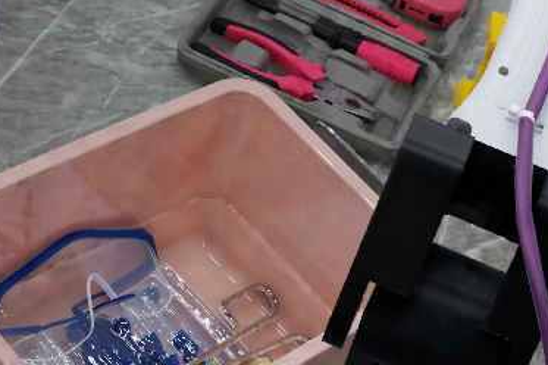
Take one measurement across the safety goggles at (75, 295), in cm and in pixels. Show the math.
Actual size ≈ 6.4 cm
Endpoints: (52, 243), (92, 331)
Size in the image = √((92 - 52)² + (331 - 243)²) = 97 px
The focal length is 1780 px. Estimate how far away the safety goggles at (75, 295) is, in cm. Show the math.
Distance = focal length × actual size / size in the image = 1780 × 6.4 / 97 = 117.4 cm
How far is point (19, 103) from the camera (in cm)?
136.4
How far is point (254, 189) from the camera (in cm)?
126.8
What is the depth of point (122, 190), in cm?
121.0
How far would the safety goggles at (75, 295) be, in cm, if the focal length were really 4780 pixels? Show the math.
Distance = focal length × actual size / size in the image = 4780 × 6.4 / 97 = 315.4 cm
